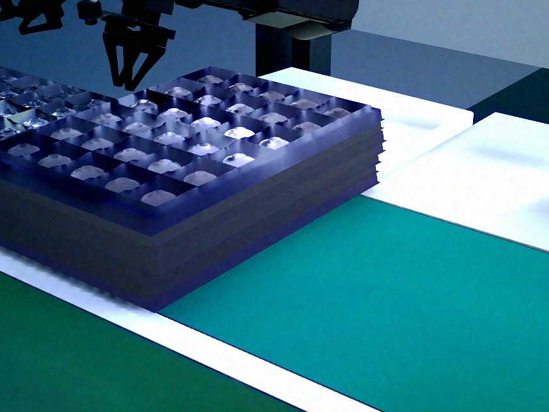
The depth of the point at (540, 268) is 1201 mm.
The z-distance from the camera to the point at (401, 150) is 1494 mm.
From the viewpoint of this photo, the point at (44, 223) is 1177 mm away.
